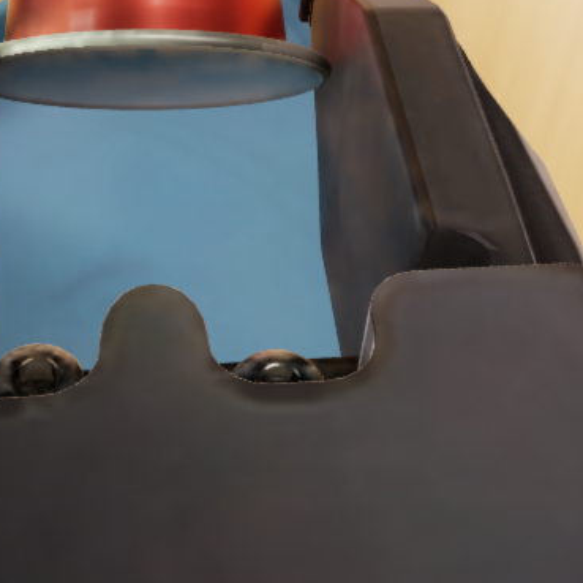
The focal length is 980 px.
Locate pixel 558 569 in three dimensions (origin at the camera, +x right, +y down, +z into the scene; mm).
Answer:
(8, 9, 32)

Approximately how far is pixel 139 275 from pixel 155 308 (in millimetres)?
161

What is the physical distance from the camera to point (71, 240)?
0.198m

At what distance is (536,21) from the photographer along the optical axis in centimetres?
19.5

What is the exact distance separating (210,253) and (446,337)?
0.525ft

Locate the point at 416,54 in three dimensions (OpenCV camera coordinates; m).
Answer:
(0.010, -0.019, 0.079)

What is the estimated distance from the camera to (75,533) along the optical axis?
0.031 meters

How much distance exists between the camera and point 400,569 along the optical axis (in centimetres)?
3.2

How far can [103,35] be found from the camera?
0.080 m

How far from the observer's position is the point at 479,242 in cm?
6.6

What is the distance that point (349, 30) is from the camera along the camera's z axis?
0.291 ft

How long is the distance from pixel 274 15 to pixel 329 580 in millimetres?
71

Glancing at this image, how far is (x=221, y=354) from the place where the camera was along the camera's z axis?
197mm

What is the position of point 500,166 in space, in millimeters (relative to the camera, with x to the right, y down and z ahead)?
(14, -9, 71)

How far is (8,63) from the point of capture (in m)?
0.087
